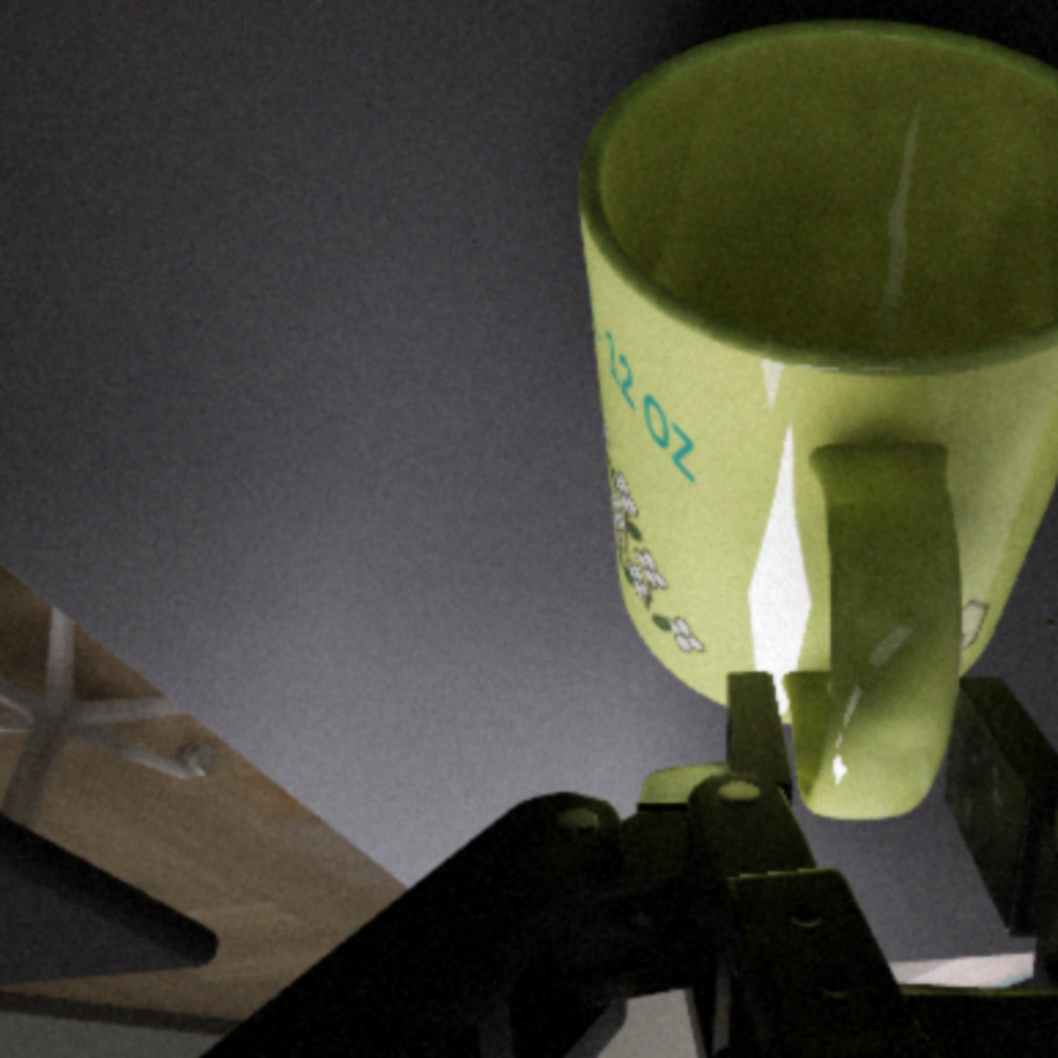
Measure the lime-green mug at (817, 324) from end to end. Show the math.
Real span ≈ 12.1 cm
Endpoints: (672, 670), (941, 30)
Span in the image = √((941 − 672)² + (670 − 30)²) = 694 px
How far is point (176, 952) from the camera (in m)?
1.530
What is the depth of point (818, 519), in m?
0.162
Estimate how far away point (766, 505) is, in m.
0.162
